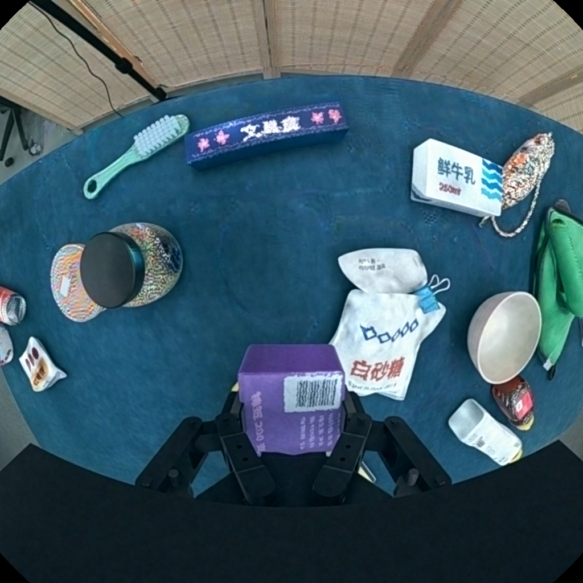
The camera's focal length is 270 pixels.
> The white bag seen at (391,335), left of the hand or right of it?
Right, I think.
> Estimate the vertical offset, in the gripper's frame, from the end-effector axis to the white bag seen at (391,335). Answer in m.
Go 0.022 m up.
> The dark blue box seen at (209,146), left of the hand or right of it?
Left, I think.
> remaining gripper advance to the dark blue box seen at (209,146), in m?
Approximately 0.087 m.
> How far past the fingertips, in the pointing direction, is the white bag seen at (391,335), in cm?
Looks like 6.4 cm.
